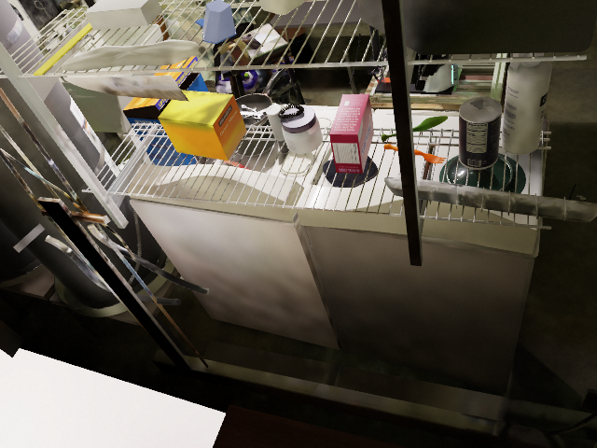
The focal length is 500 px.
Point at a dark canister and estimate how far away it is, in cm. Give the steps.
Position in the image: (480, 140)
Opposite edges: (480, 97), (480, 169)
Apparent span = 169 − 97 = 72 px
Actual span ≈ 15.8 cm
Depth = focal length × actual span / apparent span = 500 × 15.8 / 72 = 109.7 cm
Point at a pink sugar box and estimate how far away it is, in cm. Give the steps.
Position in the image: (358, 124)
Opposite edges: (351, 94), (351, 173)
Apparent span = 173 − 94 = 79 px
Actual span ≈ 19.0 cm
Depth = focal length × actual span / apparent span = 500 × 19.0 / 79 = 120.3 cm
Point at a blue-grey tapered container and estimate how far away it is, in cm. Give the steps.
Position in the image: (214, 21)
Opposite edges: (209, 2), (221, 41)
Apparent span = √((221 − 209)² + (41 − 2)²) = 41 px
Actual span ≈ 8.5 cm
Depth = focal length × actual span / apparent span = 500 × 8.5 / 41 = 103.7 cm
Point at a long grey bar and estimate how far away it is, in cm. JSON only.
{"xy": [506, 202], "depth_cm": 101.1}
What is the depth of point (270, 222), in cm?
162.3
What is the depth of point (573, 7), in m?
0.653
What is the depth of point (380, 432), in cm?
197.0
